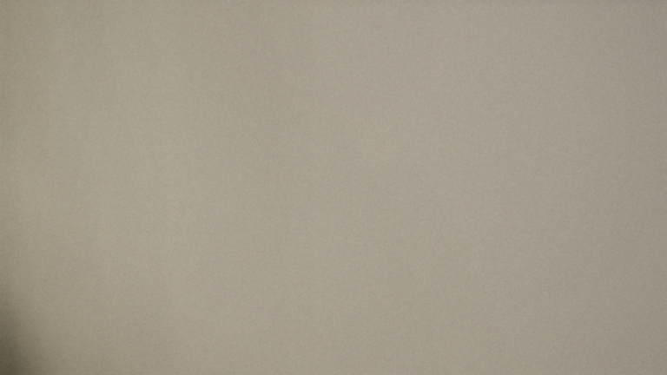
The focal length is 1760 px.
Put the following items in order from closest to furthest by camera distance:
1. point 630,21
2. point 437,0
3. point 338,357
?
point 630,21
point 437,0
point 338,357

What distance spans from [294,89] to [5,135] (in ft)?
0.28

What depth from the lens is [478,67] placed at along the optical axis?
0.21 m

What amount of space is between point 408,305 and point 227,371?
0.171 feet

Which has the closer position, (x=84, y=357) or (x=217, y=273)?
(x=217, y=273)

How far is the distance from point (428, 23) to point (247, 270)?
0.213ft

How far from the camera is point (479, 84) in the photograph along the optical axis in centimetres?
20.9

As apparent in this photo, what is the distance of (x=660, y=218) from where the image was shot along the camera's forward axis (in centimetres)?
19.4

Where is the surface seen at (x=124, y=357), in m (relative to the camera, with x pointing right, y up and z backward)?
(-0.036, -0.029, -0.303)

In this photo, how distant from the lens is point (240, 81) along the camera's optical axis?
0.808ft

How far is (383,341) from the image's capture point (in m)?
0.24

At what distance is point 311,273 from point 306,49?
0.116 feet

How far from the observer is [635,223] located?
0.20 metres

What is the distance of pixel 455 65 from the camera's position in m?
0.21

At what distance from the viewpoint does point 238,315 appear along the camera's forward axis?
270 mm

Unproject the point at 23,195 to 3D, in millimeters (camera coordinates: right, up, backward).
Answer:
(-54, -1, -309)

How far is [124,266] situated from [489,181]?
95 mm

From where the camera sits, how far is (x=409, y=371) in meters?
0.24

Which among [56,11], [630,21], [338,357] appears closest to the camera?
[630,21]

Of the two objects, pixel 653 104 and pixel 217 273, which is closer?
pixel 653 104

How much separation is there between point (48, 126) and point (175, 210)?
34mm

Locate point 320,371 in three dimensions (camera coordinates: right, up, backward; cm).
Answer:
(-0.2, -2.7, -25.8)

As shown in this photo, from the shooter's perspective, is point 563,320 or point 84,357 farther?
point 84,357
